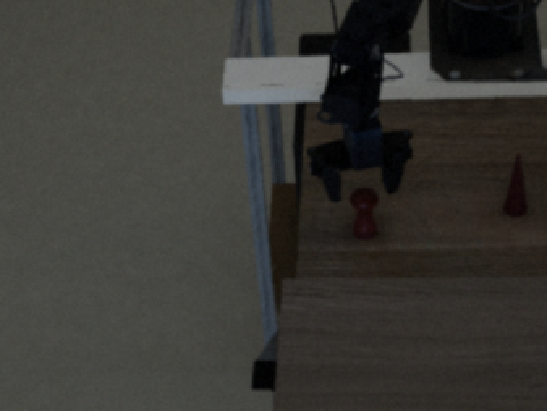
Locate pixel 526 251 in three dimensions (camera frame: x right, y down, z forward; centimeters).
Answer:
(25.1, 4.6, 151.7)

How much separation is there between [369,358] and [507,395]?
0.117 meters

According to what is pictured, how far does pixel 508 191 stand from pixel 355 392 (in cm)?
39.0

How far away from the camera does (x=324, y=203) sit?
158.8 cm

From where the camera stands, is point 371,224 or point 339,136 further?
point 339,136

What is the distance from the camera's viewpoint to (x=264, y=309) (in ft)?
7.224

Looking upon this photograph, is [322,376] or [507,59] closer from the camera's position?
[322,376]

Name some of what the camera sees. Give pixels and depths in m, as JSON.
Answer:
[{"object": "red knob-headed peg", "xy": [364, 217], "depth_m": 1.527}, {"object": "smooth pointed cone", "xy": [517, 191], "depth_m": 1.536}]

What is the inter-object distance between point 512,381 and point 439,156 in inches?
17.45

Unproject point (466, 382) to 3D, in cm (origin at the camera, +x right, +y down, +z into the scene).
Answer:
(15.7, 14.4, 123.4)

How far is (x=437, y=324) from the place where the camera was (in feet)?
4.208

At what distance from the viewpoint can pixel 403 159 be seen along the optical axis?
1.482 meters

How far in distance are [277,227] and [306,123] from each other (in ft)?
2.257

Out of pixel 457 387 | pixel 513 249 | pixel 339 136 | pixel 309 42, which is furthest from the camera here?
pixel 309 42

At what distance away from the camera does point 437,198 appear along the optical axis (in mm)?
1582

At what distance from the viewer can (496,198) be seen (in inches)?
62.06

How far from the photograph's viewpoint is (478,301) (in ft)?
4.260

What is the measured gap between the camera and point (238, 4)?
1.908m
